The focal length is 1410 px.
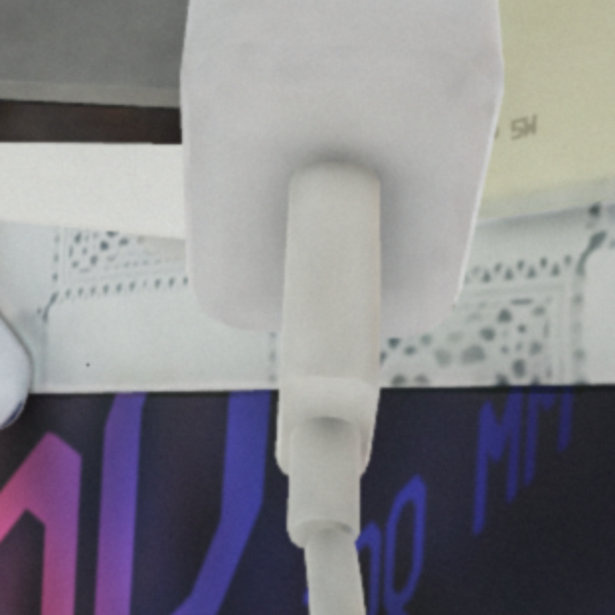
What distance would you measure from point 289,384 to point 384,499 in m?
0.28

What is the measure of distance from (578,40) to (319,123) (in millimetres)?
245

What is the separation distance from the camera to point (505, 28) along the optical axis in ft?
1.19

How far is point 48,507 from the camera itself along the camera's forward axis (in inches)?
19.00

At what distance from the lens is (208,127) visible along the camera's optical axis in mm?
117

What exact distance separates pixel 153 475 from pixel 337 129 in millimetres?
342

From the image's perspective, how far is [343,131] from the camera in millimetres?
117

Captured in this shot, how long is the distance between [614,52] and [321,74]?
0.796 ft

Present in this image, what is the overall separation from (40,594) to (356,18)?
40.0 centimetres

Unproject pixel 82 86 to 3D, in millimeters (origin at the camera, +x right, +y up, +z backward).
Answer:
(-26, 26, -163)

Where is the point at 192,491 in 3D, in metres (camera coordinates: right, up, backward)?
(-0.035, -0.056, -0.434)

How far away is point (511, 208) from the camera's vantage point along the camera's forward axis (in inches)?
14.10

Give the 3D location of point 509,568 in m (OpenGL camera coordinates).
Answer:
(0.050, -0.065, -0.353)

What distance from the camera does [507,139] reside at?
35.8cm

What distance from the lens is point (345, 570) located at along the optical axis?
0.10 metres

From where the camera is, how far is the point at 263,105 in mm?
115

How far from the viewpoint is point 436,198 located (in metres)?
0.12
